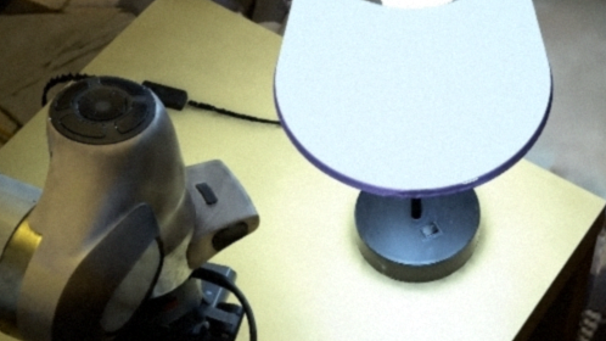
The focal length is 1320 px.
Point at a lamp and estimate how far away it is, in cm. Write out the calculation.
Position in the image: (470, 94)
Opposite edges: (275, 108), (541, 38)
Apparent size = sqrt((541 - 275)^2 + (108 - 38)^2) = 275 px
Physical size: about 21.7 cm
Distance from the camera = focal length * physical size / apparent size = 1320 * 21.7 / 275 = 104.2 cm
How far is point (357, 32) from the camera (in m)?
0.931
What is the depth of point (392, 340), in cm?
121.1
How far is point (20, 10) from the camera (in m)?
2.033
